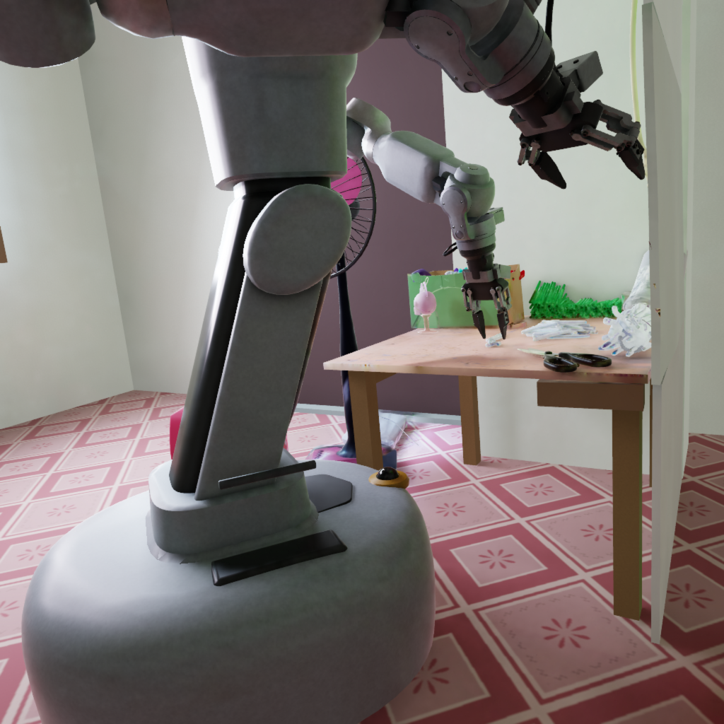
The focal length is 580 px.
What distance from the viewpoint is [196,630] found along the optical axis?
67.5cm

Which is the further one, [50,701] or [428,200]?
[428,200]

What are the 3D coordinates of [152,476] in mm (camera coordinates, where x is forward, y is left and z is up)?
(912, 328, -180)

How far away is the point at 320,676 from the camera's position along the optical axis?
70.3 centimetres

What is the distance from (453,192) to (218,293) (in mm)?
472

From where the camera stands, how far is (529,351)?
42.45 inches

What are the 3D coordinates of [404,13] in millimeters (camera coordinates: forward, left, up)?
(504, -37, 301)

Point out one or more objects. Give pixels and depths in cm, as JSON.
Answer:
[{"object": "black handled scissors", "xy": [598, 360], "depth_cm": 92.6}]

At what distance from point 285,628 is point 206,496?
0.21 meters

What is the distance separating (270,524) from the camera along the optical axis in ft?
2.70

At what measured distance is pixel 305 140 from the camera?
79.6cm

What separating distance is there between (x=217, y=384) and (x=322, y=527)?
257 millimetres

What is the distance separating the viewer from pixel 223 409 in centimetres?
79.3

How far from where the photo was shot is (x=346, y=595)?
2.399 feet

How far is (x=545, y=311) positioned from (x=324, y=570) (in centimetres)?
99.4

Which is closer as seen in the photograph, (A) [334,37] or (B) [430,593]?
(A) [334,37]

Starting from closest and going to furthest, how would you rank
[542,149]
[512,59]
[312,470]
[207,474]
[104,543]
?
[512,59], [542,149], [207,474], [104,543], [312,470]

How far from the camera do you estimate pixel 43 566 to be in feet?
2.76
